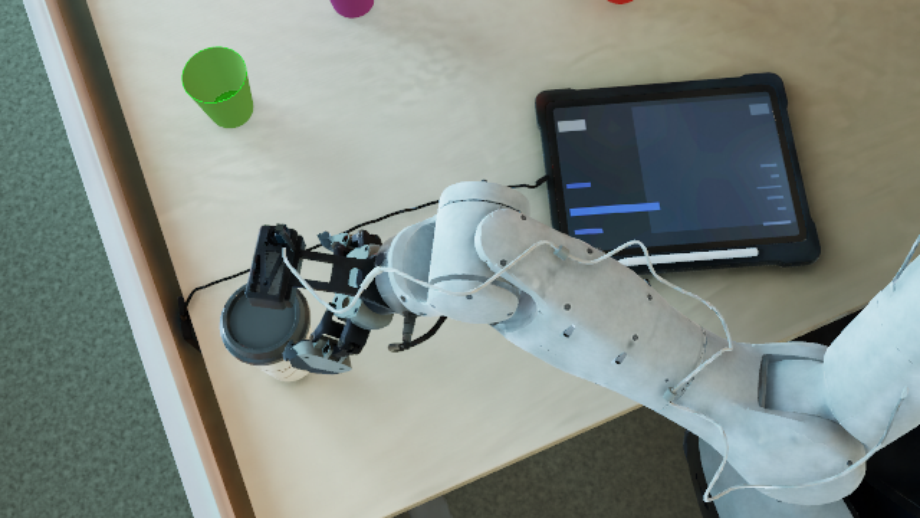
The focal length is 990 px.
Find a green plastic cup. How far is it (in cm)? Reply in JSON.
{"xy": [232, 102], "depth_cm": 119.4}
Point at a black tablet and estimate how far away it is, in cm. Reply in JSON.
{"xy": [684, 192], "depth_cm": 118.6}
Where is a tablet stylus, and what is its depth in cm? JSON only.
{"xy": [679, 256], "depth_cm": 115.0}
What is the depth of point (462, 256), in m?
0.770
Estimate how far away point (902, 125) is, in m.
1.222
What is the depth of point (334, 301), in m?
0.923
